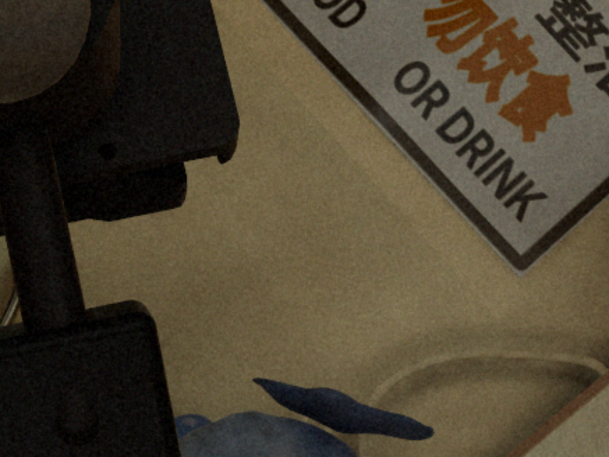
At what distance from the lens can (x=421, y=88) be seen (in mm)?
770

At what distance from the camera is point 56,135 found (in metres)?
0.571

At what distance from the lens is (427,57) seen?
77.3 cm

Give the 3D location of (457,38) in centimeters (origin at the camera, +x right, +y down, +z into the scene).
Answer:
(4.6, -5.7, 77.6)

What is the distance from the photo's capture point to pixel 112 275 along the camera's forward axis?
2.452ft

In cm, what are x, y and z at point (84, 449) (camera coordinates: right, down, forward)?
(-4.7, 4.8, 55.3)

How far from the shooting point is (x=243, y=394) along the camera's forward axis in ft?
2.423

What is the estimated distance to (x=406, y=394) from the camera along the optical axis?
2.433 ft

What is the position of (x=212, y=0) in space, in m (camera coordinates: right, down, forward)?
(-0.028, -0.069, 0.776)

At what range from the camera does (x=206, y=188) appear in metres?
0.757

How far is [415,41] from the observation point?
2.541 feet

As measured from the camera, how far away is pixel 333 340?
745 millimetres
